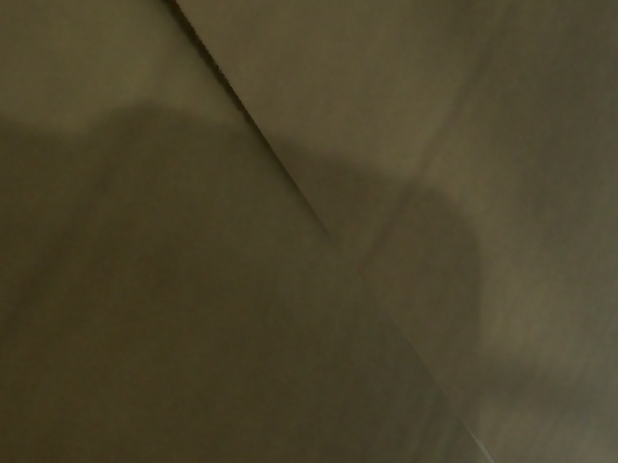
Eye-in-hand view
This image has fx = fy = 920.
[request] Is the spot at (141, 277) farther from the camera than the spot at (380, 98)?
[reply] No
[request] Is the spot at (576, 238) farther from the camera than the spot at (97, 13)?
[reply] Yes
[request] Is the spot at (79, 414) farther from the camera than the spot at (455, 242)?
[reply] No
